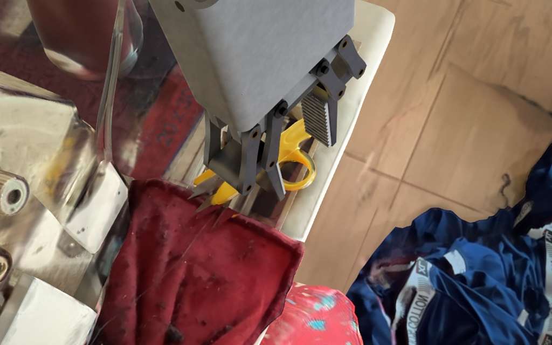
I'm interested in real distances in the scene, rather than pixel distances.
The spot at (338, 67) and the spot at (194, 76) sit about 0.122 m from each other.
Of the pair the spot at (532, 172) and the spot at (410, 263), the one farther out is the spot at (532, 172).
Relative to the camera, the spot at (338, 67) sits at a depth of 0.388 m.
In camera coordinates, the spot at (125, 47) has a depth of 0.470 m.
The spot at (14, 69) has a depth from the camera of 0.493 m.
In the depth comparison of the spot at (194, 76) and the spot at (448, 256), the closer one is the spot at (194, 76).
